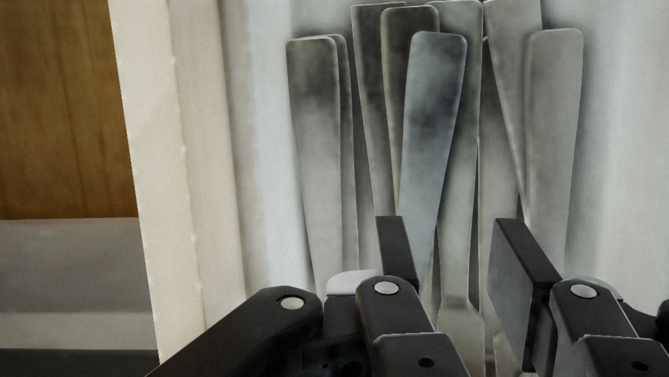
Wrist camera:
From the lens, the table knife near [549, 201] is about 22.2 centimeters away.
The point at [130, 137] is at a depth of 14.2 centimeters.
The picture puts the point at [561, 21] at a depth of 21.4 centimeters.
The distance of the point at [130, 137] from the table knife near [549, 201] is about 14.2 centimeters.
